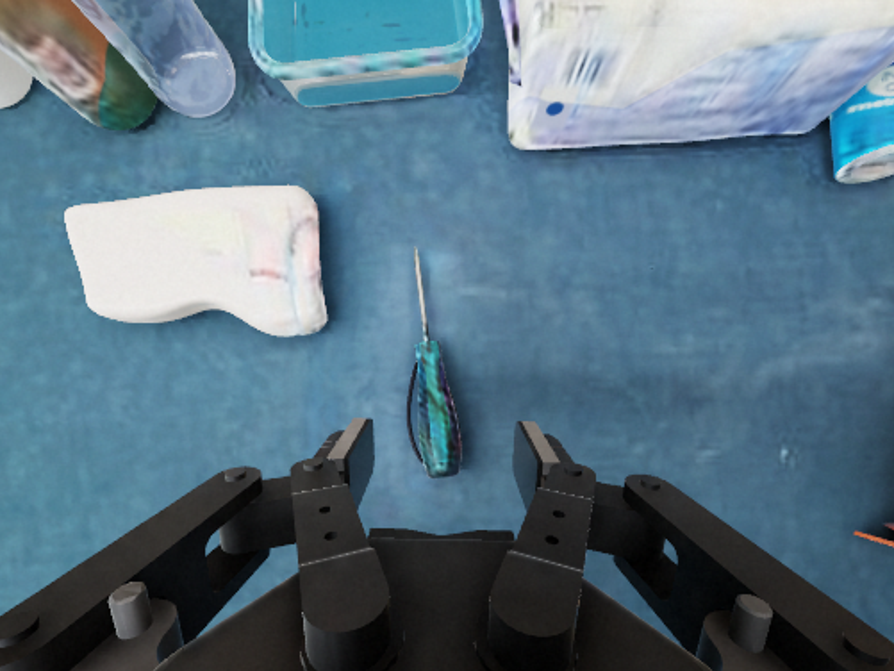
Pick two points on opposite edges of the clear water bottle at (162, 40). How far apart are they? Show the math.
Physical size ≈ 5.3 cm
Edges: (134, 66), (197, 9)
Size in the image = √((197 - 134)² + (66 - 9)²) = 85 px
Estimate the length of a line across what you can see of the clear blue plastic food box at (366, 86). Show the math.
Physical size ≈ 11.9 cm
Edges: (292, 96), (463, 74)
Size in the image = √((463 - 292)² + (96 - 74)²) = 172 px
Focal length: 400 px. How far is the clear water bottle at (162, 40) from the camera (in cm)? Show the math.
Depth = focal length · physical size / size in the image = 400 · 5.3 / 85 = 24.9 cm
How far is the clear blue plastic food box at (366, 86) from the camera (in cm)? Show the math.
Depth = focal length · physical size / size in the image = 400 · 11.9 / 172 = 27.7 cm
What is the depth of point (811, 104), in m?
0.253
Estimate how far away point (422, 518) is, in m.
0.275
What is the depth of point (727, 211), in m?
0.283
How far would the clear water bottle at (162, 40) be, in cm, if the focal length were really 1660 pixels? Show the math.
Depth = focal length · physical size / size in the image = 1660 · 5.3 / 85 = 103.5 cm
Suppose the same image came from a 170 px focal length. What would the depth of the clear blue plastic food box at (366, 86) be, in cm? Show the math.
Depth = focal length · physical size / size in the image = 170 · 11.9 / 172 = 11.8 cm
